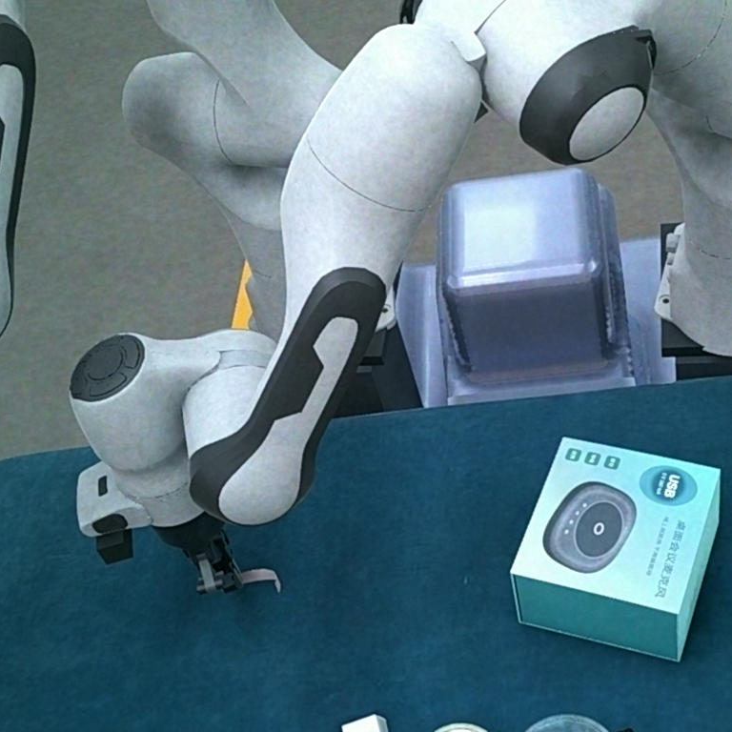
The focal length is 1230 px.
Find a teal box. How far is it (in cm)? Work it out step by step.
Position in the image: (622, 514)
Opposite edges: (591, 640), (638, 451)
Size in the image = sqrt((638 - 591)^2 + (640 - 451)^2) = 195 px
Real size ≈ 18.9 cm
Distance from the camera = focal length * real size / size in the image = 1230 * 18.9 / 195 = 119.2 cm
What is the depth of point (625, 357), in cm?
161.0
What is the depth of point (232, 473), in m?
0.97
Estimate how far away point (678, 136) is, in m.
1.21
